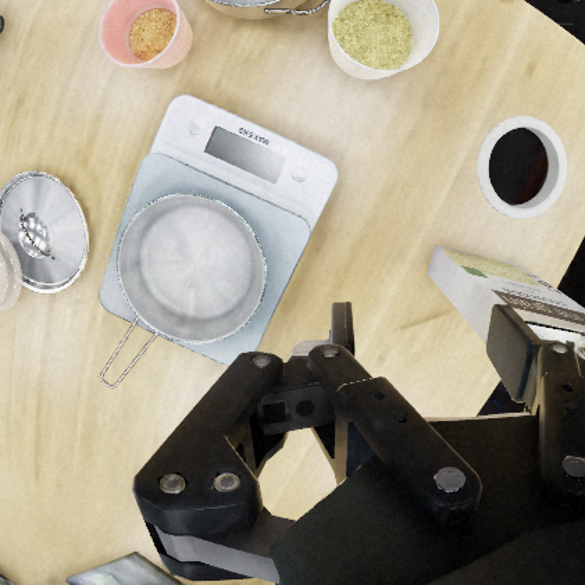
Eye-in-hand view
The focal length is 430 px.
Straight-line distance, the small steel pan at pixel (198,274) to the pink mug at pixel (117,18): 21.5 centimeters.
From the camera's viewpoint, the farther of the pink mug at pixel (117,18) and the steel lid at pixel (38,206) is the steel lid.
The image puts the small steel pan at pixel (198,274) at a depth of 35.4 centimeters.
The camera depth at the spot at pixel (96,18) is 30.3 centimeters.
The distance from the spot at pixel (506,263) to the steel lid at pixel (38,206) is 44.0 centimeters.
Measured point to point, the spot at pixel (85,443) and the spot at pixel (36,188) are 29.9 centimeters apart.
